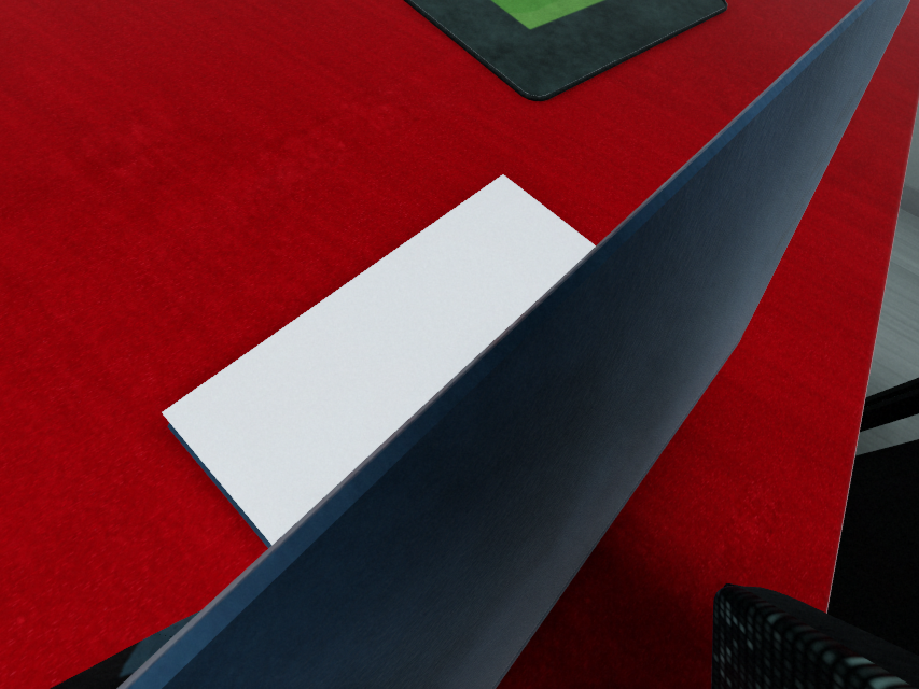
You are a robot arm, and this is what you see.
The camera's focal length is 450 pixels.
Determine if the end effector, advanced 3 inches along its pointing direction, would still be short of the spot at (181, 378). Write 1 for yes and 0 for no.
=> 1
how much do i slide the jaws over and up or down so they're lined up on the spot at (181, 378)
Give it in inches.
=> 5.1 inches to the left and 1.1 inches up
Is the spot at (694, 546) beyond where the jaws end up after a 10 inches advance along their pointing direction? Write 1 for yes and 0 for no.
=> 0
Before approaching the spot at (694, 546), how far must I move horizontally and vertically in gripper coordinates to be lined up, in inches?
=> 3.7 inches to the right and 1.8 inches down
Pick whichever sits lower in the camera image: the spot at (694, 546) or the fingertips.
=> the fingertips
